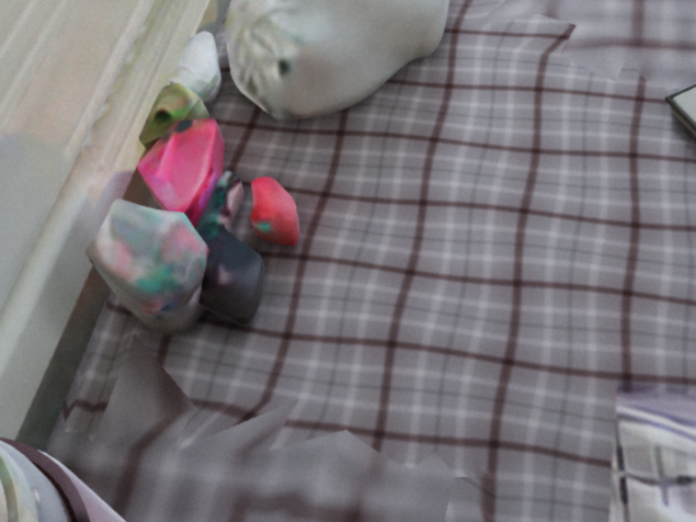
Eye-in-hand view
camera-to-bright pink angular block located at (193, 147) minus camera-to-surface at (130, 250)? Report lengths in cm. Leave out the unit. 10.5
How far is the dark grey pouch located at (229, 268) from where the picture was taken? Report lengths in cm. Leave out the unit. 60.0
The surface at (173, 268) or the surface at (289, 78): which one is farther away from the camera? surface at (289, 78)
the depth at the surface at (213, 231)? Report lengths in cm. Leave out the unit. 63.1
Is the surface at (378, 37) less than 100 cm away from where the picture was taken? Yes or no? Yes.
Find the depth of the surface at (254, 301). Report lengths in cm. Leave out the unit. 59.8
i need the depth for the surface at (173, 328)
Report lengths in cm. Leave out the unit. 60.0
